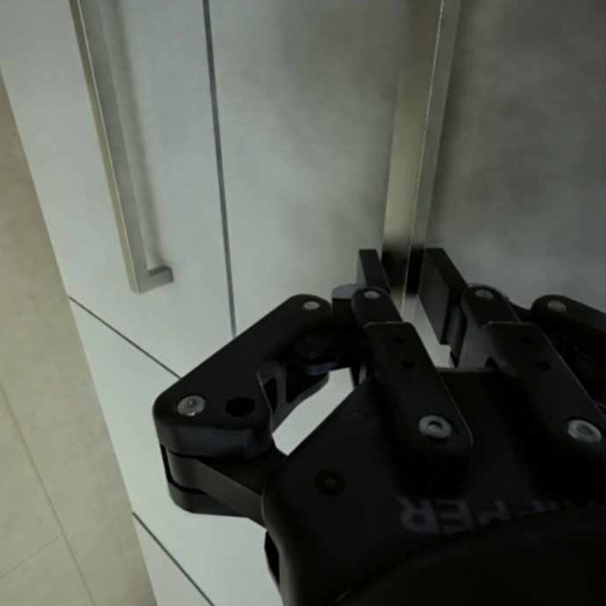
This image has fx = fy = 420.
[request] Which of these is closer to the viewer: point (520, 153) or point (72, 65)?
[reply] point (520, 153)
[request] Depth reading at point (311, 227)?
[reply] 22.3 centimeters
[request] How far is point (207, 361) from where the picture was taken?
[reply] 9.5 centimeters
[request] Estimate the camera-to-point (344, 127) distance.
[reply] 18.7 centimeters
